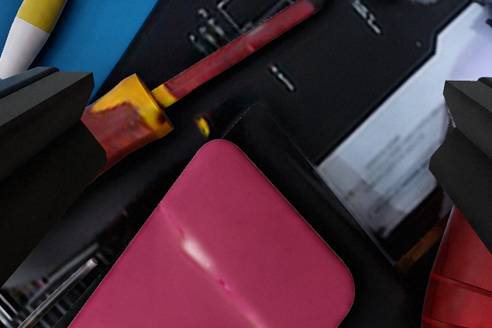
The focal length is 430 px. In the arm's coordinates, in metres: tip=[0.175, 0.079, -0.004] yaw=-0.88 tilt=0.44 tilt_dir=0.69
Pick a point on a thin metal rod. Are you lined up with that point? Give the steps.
Thin metal rod: pixel (40, 309)
Going straight down, the gripper lands at: (271, 125)
Gap right in the picture ≈ -0.086 m
Gap up in the picture ≈ -0.071 m
Picture right, in the arm's axes = (cos(yaw), sin(yaw)) = (cos(-0.88), sin(-0.88)) = (0.637, -0.771)
Picture up, in the arm's axes = (-sin(yaw), cos(yaw)) = (0.771, 0.637)
Move = gap right * picture right + gap up * picture up = -0.086 * (0.637, -0.771) + (-0.071) * (0.771, 0.637) = (-0.110, 0.021) m
Goal = tip + move = (0.175, 0.079) + (-0.110, 0.021) = (0.065, 0.100) m
Length of the move = sqrt((-0.110)^2 + 0.021^2) = 0.112 m
Lined up (within 0.02 m)? 0.112 >= 0.02, so no
